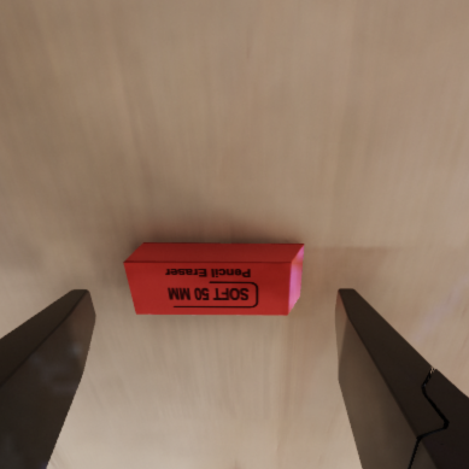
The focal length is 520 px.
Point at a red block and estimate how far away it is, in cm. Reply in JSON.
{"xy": [165, 280], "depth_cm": 13.0}
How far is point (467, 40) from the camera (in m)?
0.097
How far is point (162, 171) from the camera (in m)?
0.117
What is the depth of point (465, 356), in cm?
16.5
